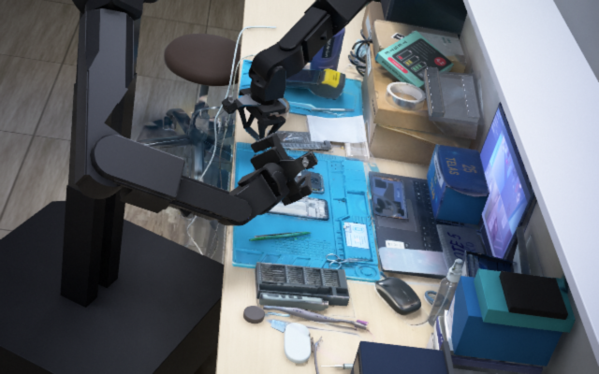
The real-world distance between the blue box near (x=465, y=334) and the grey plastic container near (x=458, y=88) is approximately 0.9 m.
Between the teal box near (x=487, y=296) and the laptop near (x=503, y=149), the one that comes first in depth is the teal box.
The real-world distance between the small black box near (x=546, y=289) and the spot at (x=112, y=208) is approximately 1.2 m.
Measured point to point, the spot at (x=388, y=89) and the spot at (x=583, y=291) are 1.2 m apart.
